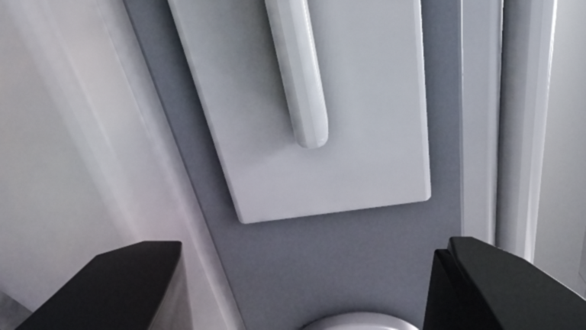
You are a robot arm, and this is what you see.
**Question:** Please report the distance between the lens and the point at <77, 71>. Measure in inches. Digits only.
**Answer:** 3.7

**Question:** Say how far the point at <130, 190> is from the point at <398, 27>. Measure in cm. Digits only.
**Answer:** 6.8

